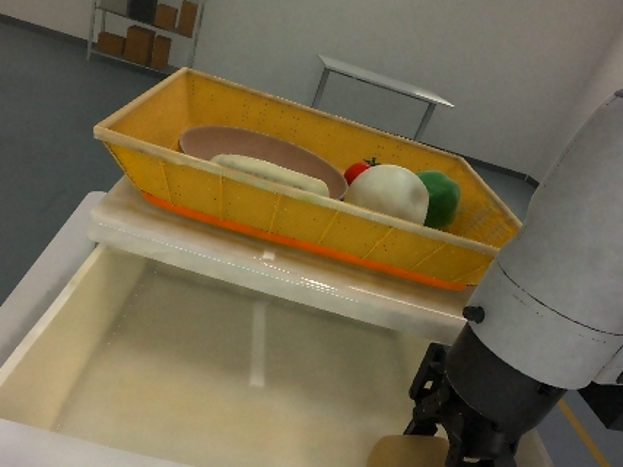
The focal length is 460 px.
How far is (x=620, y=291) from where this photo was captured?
260 millimetres

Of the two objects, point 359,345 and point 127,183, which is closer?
point 127,183

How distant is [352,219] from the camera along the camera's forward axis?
404 millimetres

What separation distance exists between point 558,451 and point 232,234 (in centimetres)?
207.1

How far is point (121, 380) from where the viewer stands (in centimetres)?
42.7

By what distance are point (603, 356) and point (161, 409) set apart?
1.141 ft

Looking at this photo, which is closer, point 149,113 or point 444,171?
point 149,113

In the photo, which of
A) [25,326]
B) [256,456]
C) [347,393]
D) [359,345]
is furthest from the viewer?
[25,326]

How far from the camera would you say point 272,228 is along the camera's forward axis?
1.405 ft

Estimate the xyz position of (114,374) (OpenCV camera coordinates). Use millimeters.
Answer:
(-187, 133, 430)

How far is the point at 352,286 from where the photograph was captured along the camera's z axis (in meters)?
0.423

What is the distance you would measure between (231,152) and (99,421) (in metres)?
0.329

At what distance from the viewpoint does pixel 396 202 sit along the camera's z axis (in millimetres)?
441

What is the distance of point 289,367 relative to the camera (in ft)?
1.701

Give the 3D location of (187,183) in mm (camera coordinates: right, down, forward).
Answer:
(-107, -43, 392)

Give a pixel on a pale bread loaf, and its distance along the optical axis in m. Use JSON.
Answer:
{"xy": [267, 172], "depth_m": 0.379}

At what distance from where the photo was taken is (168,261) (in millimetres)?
396

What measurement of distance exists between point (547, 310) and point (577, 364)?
0.127 feet
